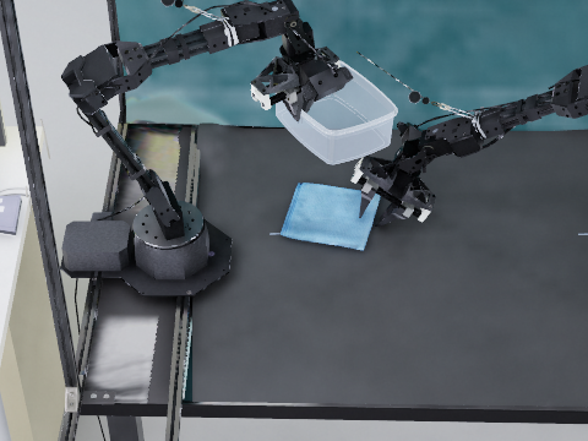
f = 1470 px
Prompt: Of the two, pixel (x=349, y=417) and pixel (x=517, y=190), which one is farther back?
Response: pixel (x=517, y=190)

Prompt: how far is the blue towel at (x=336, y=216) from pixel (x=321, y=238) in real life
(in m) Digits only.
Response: 0.07

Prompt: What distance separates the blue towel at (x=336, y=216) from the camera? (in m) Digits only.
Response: 2.69

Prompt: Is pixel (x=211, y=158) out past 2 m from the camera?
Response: Yep

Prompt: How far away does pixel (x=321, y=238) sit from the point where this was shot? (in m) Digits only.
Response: 2.64

